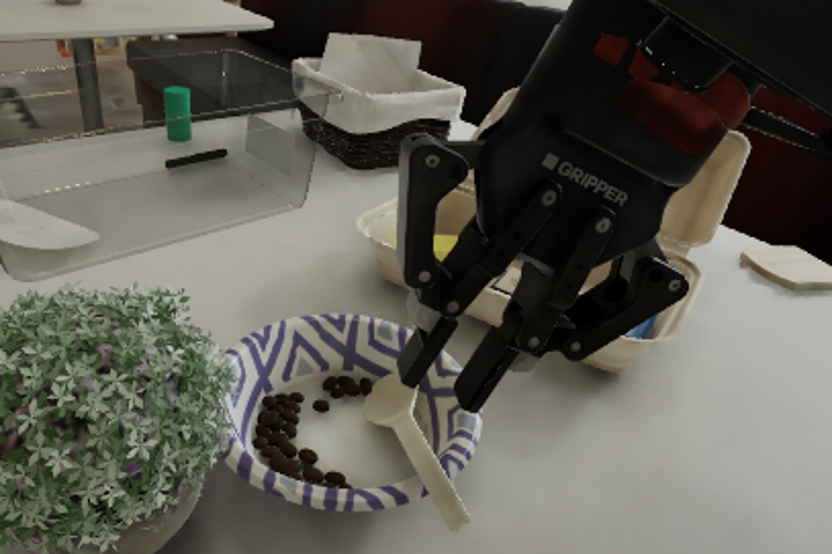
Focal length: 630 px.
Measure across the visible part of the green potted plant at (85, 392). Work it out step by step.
True size ≈ 11.3 cm
Edges: (27, 549), (124, 288)
Size in pixels = √((124 − 27)² + (549 − 288)²) = 278 px
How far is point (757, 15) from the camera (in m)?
0.141
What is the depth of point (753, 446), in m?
0.375
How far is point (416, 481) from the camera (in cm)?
29.1
